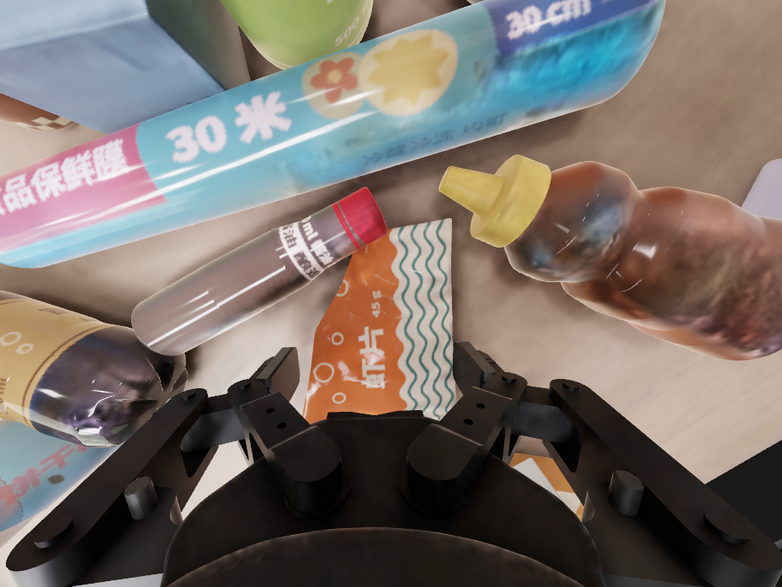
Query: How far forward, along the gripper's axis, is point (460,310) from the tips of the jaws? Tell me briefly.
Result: 1.8 centimetres more.
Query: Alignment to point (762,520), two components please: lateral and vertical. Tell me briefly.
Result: Translate 31.9 centimetres right and 15.8 centimetres down.
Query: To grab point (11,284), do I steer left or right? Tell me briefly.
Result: Looks like left.
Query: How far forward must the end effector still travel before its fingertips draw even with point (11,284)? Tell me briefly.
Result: It's 1.8 centimetres.
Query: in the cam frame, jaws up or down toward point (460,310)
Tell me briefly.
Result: Shift up.
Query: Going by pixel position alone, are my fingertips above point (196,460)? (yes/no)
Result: Yes.
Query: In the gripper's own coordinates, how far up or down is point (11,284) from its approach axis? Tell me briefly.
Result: I'd say 3.8 centimetres up.
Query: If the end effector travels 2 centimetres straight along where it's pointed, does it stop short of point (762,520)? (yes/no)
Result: yes
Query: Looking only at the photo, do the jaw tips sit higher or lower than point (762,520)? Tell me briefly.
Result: The jaw tips are higher in the photo.
